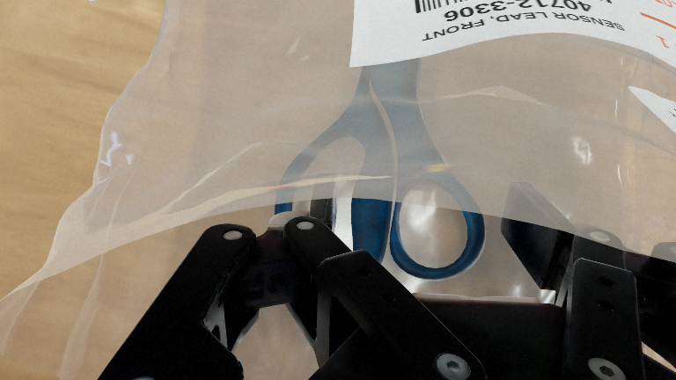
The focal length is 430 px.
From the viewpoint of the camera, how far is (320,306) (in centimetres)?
10.0

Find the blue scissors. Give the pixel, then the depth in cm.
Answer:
(432, 274), 15.8 cm

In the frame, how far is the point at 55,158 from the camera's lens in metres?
0.177

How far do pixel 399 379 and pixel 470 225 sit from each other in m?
0.101

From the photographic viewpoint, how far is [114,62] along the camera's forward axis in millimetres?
192

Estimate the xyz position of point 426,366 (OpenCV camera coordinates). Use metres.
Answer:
(0.014, 0.028, 0.069)

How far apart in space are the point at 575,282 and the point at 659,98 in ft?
0.134

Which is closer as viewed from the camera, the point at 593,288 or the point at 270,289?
the point at 593,288

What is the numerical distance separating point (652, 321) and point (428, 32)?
0.098m

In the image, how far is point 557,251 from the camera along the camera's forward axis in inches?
5.02

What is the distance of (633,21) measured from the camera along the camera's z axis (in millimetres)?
111

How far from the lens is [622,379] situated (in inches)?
2.71

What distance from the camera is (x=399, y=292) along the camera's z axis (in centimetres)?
8.6

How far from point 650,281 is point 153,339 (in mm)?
120

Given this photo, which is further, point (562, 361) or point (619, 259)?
point (619, 259)

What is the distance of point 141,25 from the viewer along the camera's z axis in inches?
7.79

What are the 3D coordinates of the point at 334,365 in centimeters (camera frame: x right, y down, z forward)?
(-0.1, 3.1, 7.7)

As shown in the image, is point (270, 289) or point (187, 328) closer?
point (187, 328)
